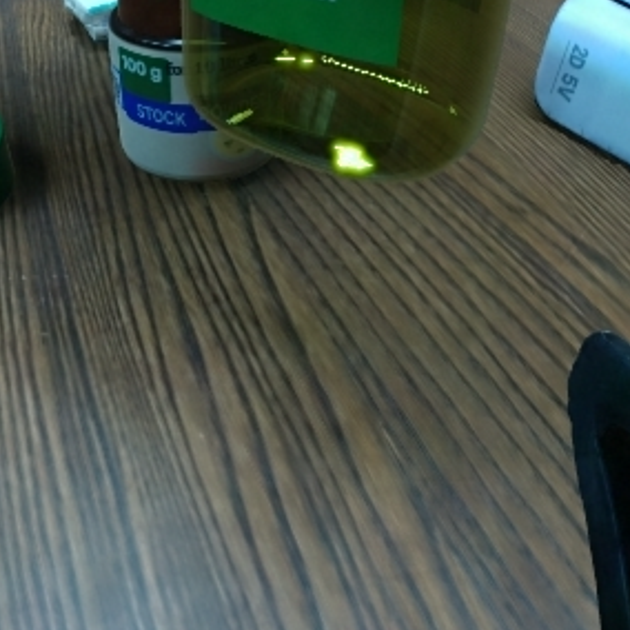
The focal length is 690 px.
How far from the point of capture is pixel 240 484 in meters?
0.176

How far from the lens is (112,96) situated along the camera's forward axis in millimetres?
303

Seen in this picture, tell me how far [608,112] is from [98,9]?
9.99 inches

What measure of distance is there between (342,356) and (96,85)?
196mm

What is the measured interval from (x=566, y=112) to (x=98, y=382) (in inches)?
9.56

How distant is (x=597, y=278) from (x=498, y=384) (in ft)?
0.233

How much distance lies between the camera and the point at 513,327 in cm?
22.2

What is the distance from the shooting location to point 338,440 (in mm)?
188

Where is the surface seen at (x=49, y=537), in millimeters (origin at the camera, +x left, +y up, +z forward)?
(66, -56, 159)

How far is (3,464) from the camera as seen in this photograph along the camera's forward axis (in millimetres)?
171

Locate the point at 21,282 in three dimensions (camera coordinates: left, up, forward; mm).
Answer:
(98, 11, 218)

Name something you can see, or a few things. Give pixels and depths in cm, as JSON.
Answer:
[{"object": "yellow oil bottle", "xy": [333, 3], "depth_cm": 9.9}]

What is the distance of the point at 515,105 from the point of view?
32.7 cm

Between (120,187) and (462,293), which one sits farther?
(120,187)

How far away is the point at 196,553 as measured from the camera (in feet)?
0.528

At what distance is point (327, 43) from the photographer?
104 mm

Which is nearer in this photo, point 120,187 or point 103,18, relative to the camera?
point 120,187

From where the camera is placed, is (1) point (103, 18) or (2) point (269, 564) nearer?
(2) point (269, 564)
